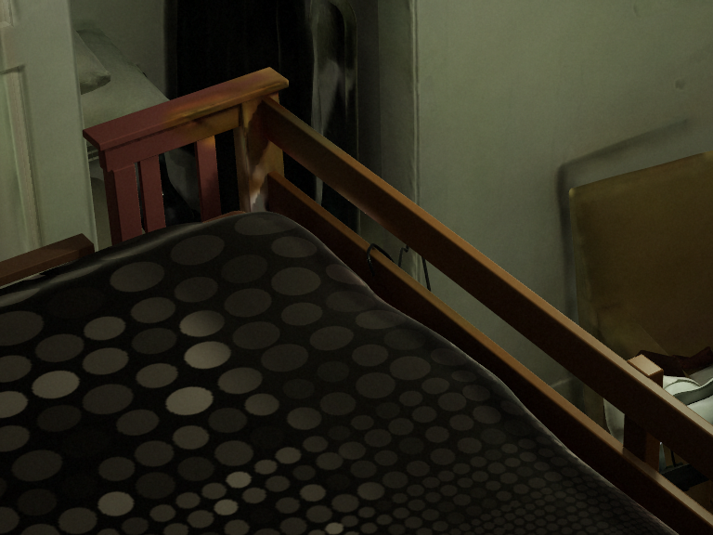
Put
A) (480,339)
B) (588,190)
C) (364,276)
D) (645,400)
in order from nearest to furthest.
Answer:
(645,400)
(480,339)
(364,276)
(588,190)

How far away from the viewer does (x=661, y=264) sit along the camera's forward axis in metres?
5.237

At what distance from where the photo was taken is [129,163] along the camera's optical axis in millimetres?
3563

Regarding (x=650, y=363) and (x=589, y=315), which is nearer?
(x=650, y=363)

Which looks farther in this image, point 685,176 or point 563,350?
point 685,176

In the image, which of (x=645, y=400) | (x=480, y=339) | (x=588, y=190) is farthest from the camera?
(x=588, y=190)

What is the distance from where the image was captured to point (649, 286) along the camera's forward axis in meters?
5.239

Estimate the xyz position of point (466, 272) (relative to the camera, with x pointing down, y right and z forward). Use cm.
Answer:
(0.8, 16.8, 323.0)

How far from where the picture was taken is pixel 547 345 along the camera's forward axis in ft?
10.146

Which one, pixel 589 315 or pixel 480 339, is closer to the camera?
pixel 480 339

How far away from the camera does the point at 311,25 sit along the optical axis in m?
5.096

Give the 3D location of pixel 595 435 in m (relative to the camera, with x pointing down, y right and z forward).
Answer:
(0.243, 0.347, 3.059)

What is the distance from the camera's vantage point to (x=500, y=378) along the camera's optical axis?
3247 mm

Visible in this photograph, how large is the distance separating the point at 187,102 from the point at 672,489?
1.144 metres

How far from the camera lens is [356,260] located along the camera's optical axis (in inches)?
139.31

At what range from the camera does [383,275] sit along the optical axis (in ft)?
11.391

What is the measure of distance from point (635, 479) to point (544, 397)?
0.709 feet

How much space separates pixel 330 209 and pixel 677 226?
88.2 cm

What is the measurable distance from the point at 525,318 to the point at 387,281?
405mm

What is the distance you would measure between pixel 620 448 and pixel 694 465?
18.7cm

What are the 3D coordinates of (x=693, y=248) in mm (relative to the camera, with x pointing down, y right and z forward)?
(-47, 840, 5259)

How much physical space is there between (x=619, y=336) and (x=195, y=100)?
71.19 inches

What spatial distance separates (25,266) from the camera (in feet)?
11.841
